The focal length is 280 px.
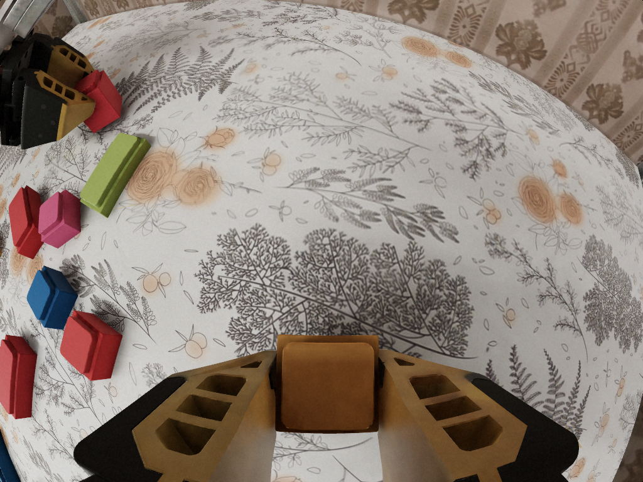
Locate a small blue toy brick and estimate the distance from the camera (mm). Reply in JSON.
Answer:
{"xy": [51, 299], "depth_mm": 116}

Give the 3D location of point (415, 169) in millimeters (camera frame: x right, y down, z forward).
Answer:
(60, -46, 166)

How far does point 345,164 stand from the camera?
16.7 centimetres

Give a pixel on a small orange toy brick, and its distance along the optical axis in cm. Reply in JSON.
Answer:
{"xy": [338, 383], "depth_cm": 7.1}

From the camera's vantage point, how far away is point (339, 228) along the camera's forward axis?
0.502 ft

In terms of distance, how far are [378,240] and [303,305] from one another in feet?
0.177

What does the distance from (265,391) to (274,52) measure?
25.6 cm

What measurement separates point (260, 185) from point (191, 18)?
29.6 centimetres

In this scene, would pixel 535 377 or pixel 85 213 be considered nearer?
pixel 535 377

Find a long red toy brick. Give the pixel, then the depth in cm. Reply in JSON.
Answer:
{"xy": [24, 238], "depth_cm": 13.1}

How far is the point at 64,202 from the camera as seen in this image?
5.53 inches

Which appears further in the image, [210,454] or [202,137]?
[202,137]

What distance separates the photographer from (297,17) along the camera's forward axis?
232 mm

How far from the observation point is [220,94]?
19.0 centimetres

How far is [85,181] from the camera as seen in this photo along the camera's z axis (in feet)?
0.550

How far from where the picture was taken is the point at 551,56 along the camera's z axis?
193 mm

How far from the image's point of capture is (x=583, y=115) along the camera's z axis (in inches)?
8.87

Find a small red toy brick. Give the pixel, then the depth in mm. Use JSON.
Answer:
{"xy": [102, 95], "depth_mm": 151}

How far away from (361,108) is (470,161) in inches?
3.39

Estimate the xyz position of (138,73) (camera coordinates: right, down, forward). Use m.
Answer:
(-0.194, -0.178, 0.210)

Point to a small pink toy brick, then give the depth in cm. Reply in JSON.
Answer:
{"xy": [64, 210], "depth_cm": 13.9}

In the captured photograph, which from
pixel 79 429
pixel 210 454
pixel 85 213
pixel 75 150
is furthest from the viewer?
pixel 75 150
